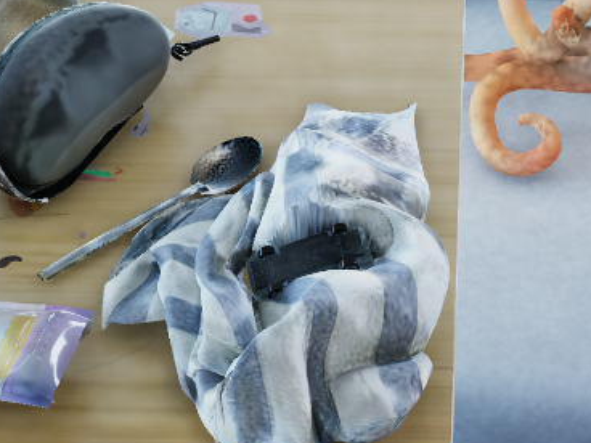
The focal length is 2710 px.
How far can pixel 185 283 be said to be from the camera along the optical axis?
1.460 meters

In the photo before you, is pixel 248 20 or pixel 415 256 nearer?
pixel 415 256

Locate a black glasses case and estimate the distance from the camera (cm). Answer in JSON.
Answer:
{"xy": [71, 93], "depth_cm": 155.5}

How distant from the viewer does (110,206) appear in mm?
1564

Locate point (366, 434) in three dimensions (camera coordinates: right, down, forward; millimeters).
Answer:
(37, 109, 1384)

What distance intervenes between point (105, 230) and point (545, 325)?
0.805 metres

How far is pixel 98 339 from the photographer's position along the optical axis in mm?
1470

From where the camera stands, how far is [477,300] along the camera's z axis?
230.6 cm

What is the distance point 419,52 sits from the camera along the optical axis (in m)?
1.678

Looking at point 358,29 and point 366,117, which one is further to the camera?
point 358,29

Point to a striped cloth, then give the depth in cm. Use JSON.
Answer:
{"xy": [277, 366], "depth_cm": 136.7}

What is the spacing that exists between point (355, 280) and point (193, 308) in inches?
4.01

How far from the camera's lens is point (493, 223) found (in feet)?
7.822

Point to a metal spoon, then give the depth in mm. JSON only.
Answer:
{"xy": [220, 170], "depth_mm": 1582}

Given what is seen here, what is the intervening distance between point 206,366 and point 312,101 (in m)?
0.281

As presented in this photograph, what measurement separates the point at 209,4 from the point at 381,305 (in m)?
0.388

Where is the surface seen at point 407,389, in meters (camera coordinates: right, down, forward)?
(0.057, 0.086, 1.388)

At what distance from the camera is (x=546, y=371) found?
2.242 metres

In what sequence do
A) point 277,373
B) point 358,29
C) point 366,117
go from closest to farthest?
point 277,373, point 366,117, point 358,29

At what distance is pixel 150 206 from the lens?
1563 mm
